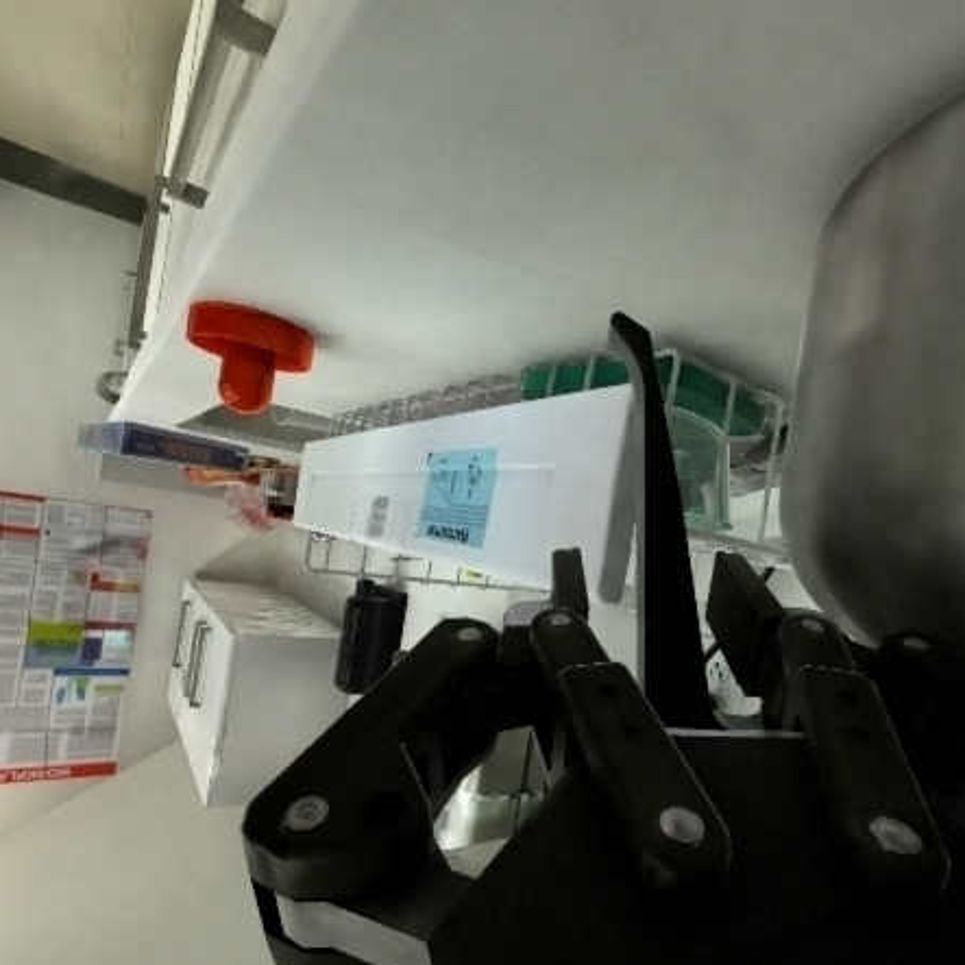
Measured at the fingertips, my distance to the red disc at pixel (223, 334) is 0.318 m.
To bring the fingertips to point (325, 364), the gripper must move 0.199 m left, 0.009 m up and 0.348 m forward.
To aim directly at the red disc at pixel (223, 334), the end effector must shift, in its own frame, up.
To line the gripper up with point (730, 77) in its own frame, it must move 0.117 m up.
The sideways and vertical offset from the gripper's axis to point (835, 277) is 0.045 m right and 0.076 m up.
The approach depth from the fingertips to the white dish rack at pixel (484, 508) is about 0.184 m.
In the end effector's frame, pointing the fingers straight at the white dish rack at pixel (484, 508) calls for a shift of 0.062 m left and 0.049 m down.
